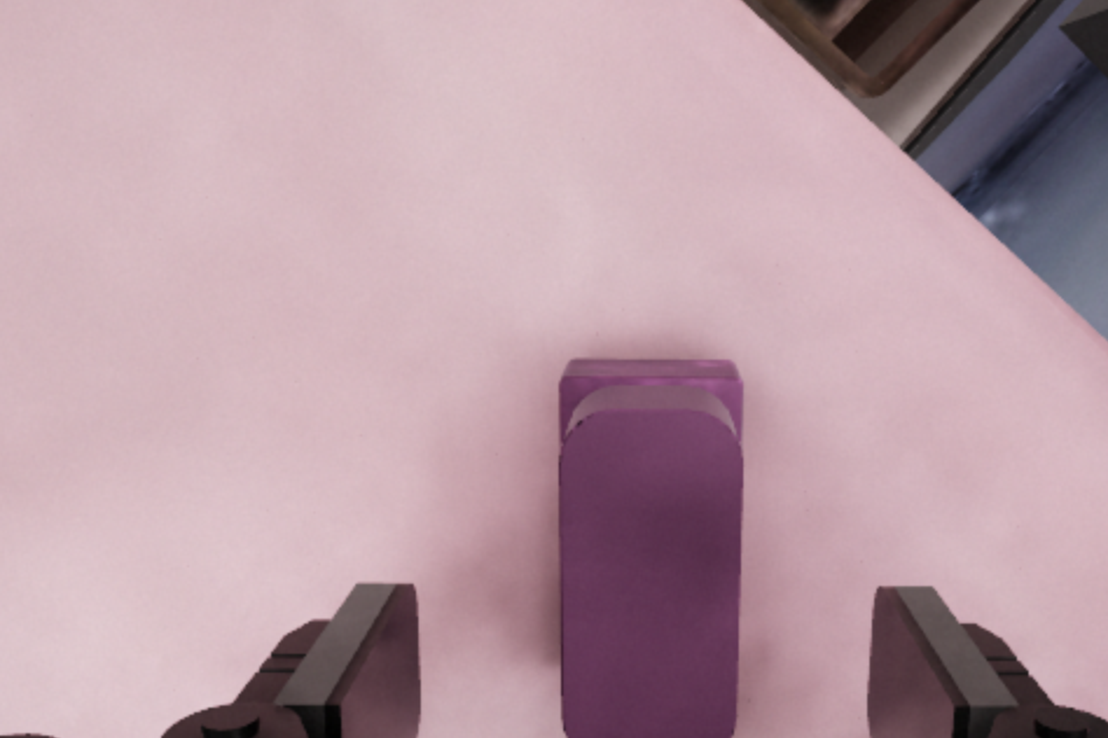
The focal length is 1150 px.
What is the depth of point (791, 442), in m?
0.22
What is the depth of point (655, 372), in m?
0.20
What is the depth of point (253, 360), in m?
0.21
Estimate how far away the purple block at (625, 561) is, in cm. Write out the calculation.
Physical span: about 2.8 cm
Endpoints: (558, 561), (740, 561)
Apparent span = 740 - 558 = 182 px
Depth = focal length * physical span / apparent span = 1150 * 2.8 / 182 = 17.7 cm
